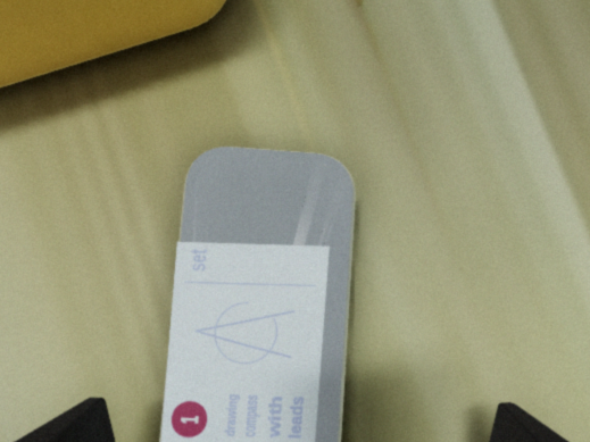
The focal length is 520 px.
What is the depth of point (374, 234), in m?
0.146
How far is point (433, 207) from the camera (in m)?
0.147
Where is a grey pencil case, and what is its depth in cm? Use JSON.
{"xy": [277, 278], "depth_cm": 12.6}
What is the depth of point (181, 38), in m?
0.150
